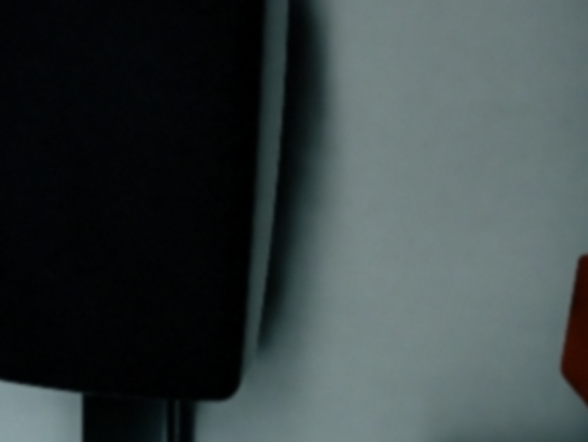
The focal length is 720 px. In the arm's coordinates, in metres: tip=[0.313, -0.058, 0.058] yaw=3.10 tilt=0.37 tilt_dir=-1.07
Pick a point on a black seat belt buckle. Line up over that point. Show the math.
Black seat belt buckle: at (93, 173)
Where the gripper would land: (293, 268)
Error right in the picture: about -0.026 m
Error up in the picture: about 0.018 m
Picture right, in the arm's axes = (cos(yaw), sin(yaw)) = (cos(3.10), sin(3.10)) = (-0.999, 0.042)
Picture up, in the arm's axes = (-sin(yaw), cos(yaw)) = (-0.042, -0.999)
Move = error right * picture right + error up * picture up = -0.026 * (-0.999, 0.042) + 0.018 * (-0.042, -0.999) = (0.025, -0.019) m
Goal = tip + move = (0.313, -0.058) + (0.025, -0.019) = (0.338, -0.077) m
Length of the move = sqrt(0.025^2 + (-0.019)^2) = 0.031 m
Already lined up (within 0.02 m)? 0.031 >= 0.02, so no
